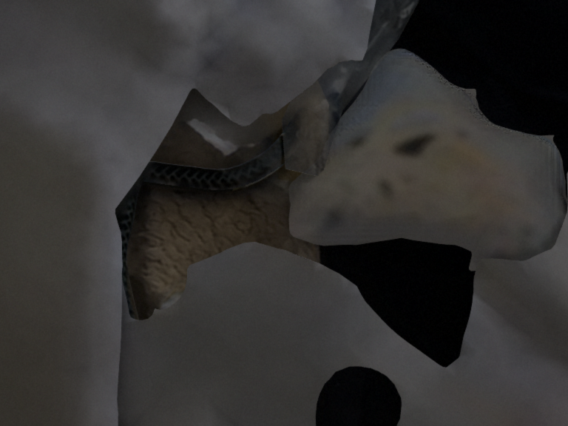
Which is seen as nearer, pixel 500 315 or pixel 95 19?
pixel 500 315

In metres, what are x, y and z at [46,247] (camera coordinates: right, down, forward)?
(-0.138, 0.020, 0.468)

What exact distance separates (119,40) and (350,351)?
0.247 metres

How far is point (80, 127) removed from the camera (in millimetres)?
489

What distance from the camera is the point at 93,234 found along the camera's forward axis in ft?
1.526

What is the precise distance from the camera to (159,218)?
1.735 ft

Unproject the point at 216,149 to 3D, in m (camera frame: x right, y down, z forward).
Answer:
(-0.047, -0.045, 0.561)

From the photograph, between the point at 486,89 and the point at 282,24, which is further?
the point at 486,89

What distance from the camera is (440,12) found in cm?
66.2

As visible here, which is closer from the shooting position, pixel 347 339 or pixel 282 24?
pixel 347 339

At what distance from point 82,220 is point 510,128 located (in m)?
0.318

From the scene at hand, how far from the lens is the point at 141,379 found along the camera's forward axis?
1.503 feet

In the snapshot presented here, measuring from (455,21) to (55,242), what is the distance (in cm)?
37.7

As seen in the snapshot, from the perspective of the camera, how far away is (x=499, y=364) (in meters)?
0.446

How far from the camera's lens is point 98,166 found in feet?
1.562

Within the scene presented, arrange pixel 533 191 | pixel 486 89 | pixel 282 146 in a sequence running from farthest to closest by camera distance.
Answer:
pixel 486 89 > pixel 282 146 > pixel 533 191

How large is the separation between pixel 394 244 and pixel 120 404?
0.205 metres

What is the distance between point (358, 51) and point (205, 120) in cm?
12.4

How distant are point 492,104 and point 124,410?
351 millimetres

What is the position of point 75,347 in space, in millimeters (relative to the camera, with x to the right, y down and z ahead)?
(-116, 75, 446)

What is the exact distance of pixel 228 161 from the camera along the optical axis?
557 millimetres

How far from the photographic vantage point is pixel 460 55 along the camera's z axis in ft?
2.088

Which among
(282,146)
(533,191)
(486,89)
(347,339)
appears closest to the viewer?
(347,339)
